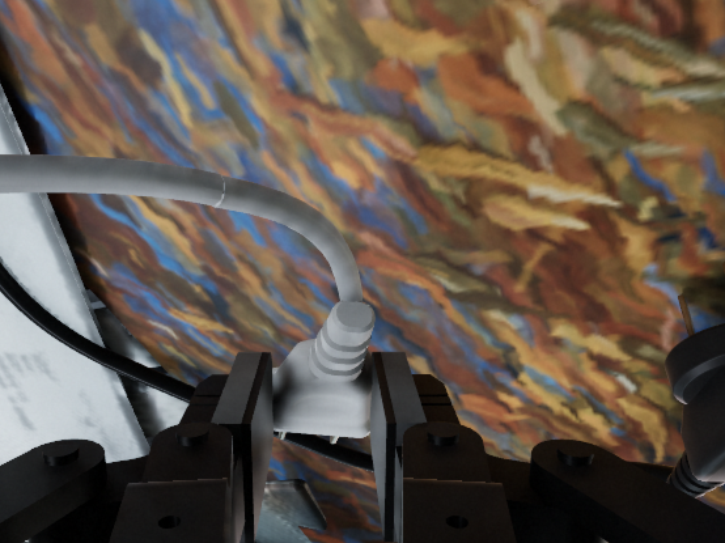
Q1. What left-right and up-down translation of the end effector aligns it with the black power cord plug at 715,372, leaving depth alone, in inches? Positive means right and up.
A1. (3.5, 0.0)

Q2. what sideways move puts the gripper in line with the black power cord at 92,352, in inches? Positive means right.
A2. -3.0

Q3. What is the remaining forward travel for the fingers to reach the black power cord at 92,352, in inches?
A3. 3.4

